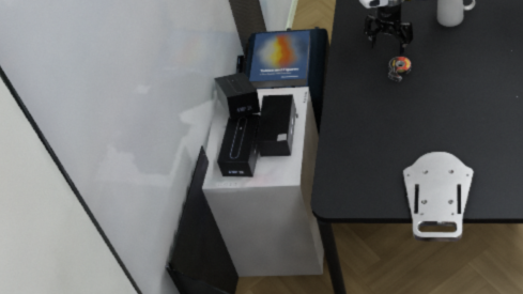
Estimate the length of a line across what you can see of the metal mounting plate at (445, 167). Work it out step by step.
Real size ≈ 16.2 cm
Edges: (407, 196), (468, 196)
Size in the image = 468 − 407 = 61 px
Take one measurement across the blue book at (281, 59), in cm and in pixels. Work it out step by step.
Real size ≈ 20.9 cm
Edges: (252, 59), (310, 59)
Size in the image = 310 − 252 = 58 px
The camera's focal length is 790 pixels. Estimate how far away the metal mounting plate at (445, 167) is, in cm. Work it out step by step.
Distance from the camera = focal length × real size / size in the image = 790 × 16.2 / 61 = 209.8 cm
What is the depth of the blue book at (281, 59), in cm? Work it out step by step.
Distance from the camera = focal length × real size / size in the image = 790 × 20.9 / 58 = 284.7 cm
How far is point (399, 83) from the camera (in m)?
2.39
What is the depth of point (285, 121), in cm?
252.6
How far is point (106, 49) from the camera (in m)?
1.88
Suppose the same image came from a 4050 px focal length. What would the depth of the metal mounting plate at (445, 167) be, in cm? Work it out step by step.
Distance from the camera = focal length × real size / size in the image = 4050 × 16.2 / 61 = 1075.6 cm
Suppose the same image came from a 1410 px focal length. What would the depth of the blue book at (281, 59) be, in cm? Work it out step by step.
Distance from the camera = focal length × real size / size in the image = 1410 × 20.9 / 58 = 508.1 cm
